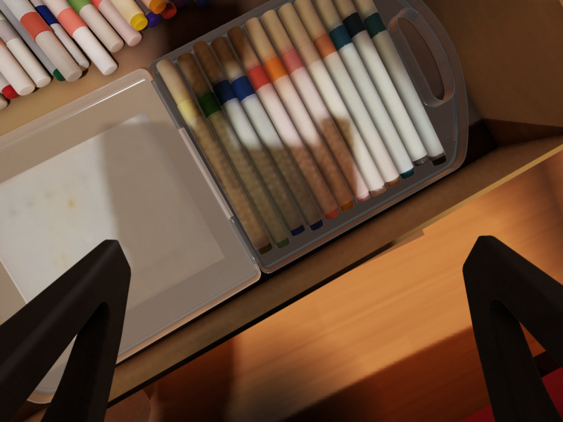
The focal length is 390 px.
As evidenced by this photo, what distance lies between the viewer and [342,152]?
238mm

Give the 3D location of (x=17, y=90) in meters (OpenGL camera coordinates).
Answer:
(-0.143, 0.065, -0.213)

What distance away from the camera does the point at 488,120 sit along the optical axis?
0.843 feet

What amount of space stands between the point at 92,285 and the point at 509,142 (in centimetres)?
25.6

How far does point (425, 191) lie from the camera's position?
25.2 cm

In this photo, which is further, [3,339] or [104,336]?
[104,336]

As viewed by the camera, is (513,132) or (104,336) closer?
(104,336)

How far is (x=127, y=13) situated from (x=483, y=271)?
21.8 cm

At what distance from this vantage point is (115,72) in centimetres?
23.3

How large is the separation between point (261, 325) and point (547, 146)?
0.59m

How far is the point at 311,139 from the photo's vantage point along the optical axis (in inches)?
9.27

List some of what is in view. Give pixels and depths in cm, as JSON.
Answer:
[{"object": "white marker", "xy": [250, 68], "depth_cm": 23.1}]

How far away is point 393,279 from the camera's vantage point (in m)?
0.74

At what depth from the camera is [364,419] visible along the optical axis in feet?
2.44

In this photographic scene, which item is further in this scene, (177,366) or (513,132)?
(513,132)

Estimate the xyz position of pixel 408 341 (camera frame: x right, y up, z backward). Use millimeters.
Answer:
(241, -248, -748)

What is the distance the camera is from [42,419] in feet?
0.28

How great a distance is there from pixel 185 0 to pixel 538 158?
206mm
